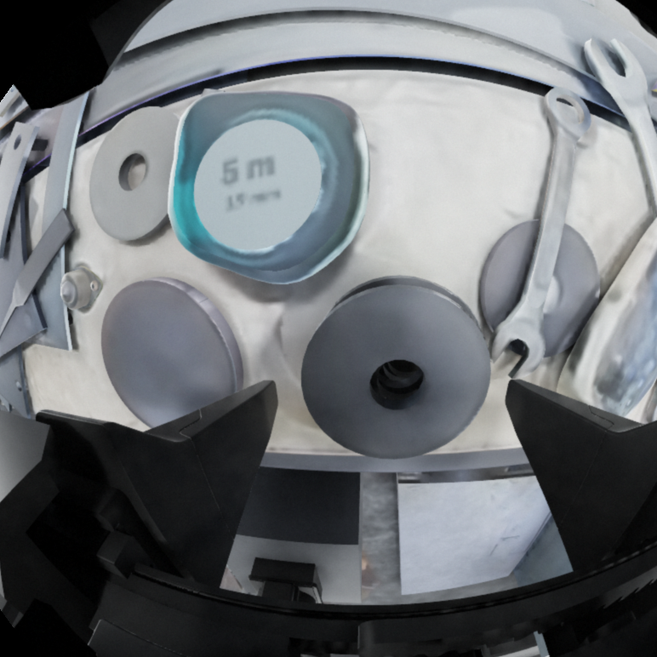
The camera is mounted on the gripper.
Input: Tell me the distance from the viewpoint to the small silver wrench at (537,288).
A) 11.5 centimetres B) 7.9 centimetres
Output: A) 11.5 centimetres
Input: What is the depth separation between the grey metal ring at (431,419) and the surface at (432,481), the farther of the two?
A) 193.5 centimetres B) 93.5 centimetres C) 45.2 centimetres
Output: B) 93.5 centimetres
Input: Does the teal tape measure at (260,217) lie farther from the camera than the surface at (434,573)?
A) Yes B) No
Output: B) No
